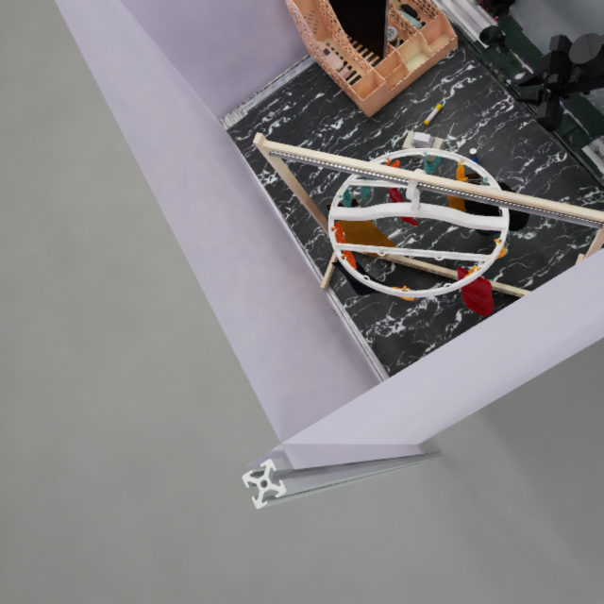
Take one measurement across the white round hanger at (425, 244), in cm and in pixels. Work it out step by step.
Real size ~ 31.7 cm
Opposite edges: (329, 215), (491, 264)
Size in the image = sqrt((491 - 329)**2 + (264 - 215)**2) = 169 px
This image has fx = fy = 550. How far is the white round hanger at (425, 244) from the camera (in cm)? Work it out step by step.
Distance = focal length * real size / size in the image = 550 * 31.7 / 169 = 103.2 cm
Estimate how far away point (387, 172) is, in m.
0.915
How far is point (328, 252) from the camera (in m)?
1.567
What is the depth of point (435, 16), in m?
1.587
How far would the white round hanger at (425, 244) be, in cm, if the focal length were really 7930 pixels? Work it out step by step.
Distance = focal length * real size / size in the image = 7930 * 31.7 / 169 = 1487.5 cm
